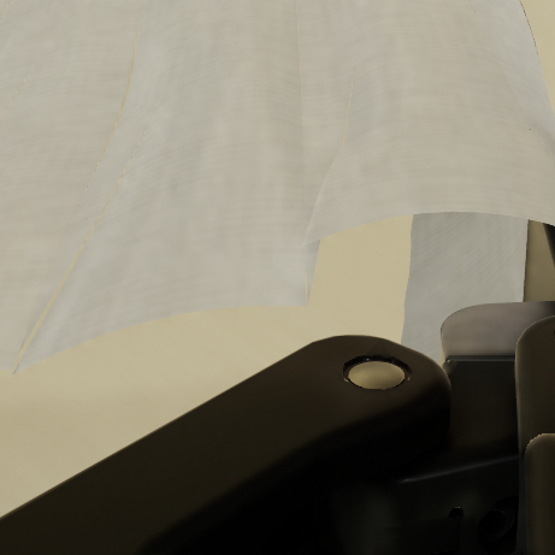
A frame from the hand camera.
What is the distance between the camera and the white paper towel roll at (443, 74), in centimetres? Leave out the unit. 20.1
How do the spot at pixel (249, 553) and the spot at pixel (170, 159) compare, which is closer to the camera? spot at pixel (249, 553)
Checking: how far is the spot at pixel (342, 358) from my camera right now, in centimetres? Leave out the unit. 12.3
